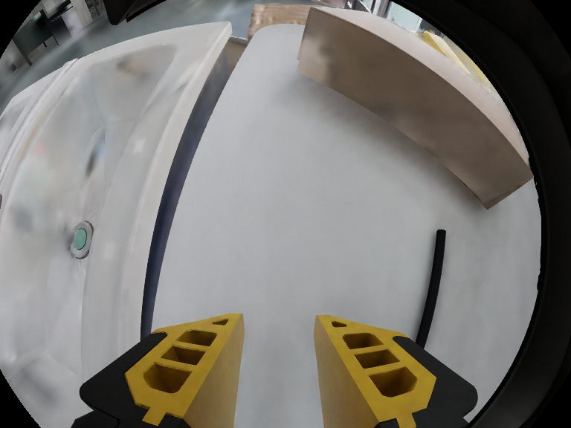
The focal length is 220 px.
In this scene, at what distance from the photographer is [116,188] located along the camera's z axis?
0.15m

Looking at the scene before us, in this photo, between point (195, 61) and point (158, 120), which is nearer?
point (158, 120)

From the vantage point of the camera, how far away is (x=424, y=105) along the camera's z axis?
0.16 metres

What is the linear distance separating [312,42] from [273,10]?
46.7 cm

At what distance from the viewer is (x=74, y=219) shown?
25.5 centimetres

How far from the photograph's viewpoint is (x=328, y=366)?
2.42 inches

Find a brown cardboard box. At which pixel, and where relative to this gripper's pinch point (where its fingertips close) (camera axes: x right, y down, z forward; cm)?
[381, 82], offset (9.2, -17.0, 8.3)

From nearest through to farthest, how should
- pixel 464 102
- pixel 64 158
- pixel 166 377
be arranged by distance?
pixel 166 377 → pixel 464 102 → pixel 64 158

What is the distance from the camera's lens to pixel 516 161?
12.5cm

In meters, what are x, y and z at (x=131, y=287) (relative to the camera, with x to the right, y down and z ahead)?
(-0.113, 0.054, 0.132)

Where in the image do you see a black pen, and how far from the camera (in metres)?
(426, 327), 0.142 metres

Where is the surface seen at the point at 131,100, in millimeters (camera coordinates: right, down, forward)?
(-261, -193, 284)

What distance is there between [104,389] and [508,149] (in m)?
0.28

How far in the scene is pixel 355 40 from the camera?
0.16 meters

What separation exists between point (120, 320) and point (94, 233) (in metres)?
0.07

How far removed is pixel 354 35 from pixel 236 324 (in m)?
0.24

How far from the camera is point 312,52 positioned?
0.610ft

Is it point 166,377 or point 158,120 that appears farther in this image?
point 158,120

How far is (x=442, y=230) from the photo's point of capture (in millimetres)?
172
